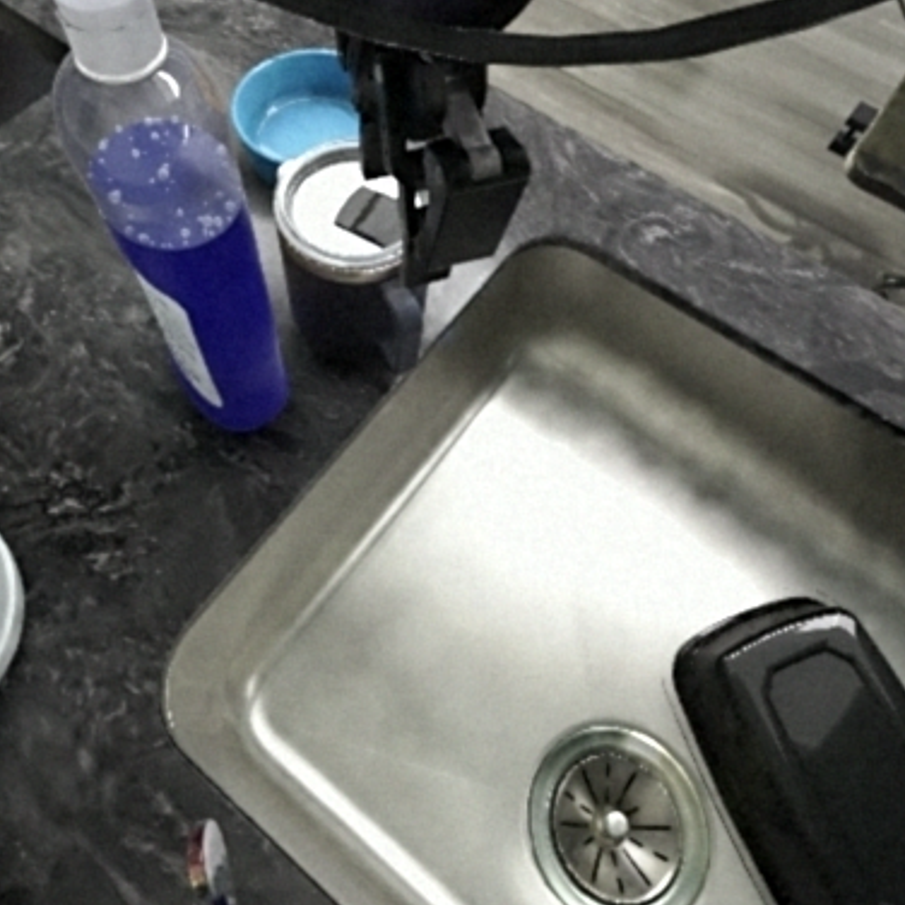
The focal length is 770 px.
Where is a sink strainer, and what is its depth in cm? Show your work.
Position in the image: (622, 862)
Edge pixels: (562, 856), (671, 802)
Span in pixels = √((671 - 562)² + (856 - 802)²) = 122 px
Actual span ≈ 8.2 cm
Depth = focal length × actual span / span in pixels = 770 × 8.2 / 122 = 51.8 cm
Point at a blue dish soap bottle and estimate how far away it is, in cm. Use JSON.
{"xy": [186, 181], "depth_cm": 27.6}
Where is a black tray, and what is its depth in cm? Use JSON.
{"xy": [894, 824], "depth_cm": 45.5}
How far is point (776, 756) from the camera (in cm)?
47.1
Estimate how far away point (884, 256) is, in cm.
161.8
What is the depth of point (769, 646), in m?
0.502
